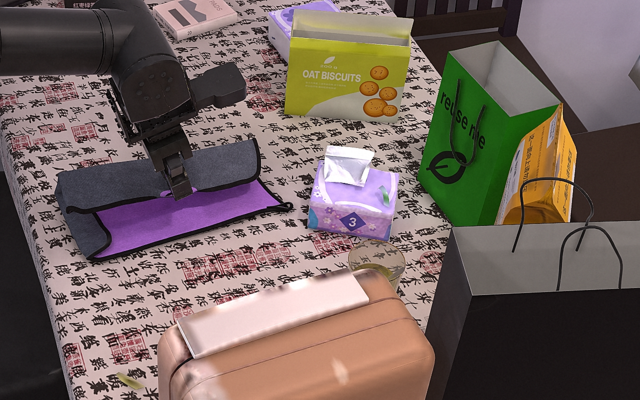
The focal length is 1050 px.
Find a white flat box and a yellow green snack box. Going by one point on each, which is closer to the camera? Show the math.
White flat box: pixel (228, 318), depth ≈ 114.5 cm
Yellow green snack box: pixel (336, 54), depth ≈ 169.2 cm
Compare the depths: 114.5 < 169.2
Closer: white flat box
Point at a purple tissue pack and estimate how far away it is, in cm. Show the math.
Position in the image: (355, 192)
Opposite edges: (347, 234), (361, 149)
Span in the image = √((361 − 347)² + (234 − 149)²) = 86 px
Actual span ≈ 13.1 cm
Depth = focal length × actual span / span in the image = 1050 × 13.1 / 86 = 159.9 cm
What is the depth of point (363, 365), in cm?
113.3
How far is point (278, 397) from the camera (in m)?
1.095
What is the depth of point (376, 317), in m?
1.181
